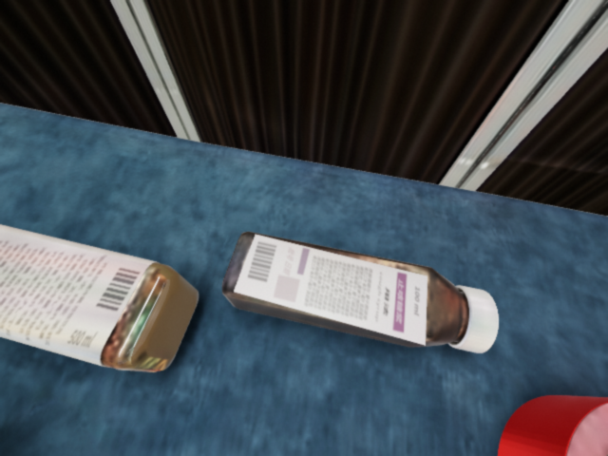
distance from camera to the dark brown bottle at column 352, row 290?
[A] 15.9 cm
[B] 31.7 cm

A

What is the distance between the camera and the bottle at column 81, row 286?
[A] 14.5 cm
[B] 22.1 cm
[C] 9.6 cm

A

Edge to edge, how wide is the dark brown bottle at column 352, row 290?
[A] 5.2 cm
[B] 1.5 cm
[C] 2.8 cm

A

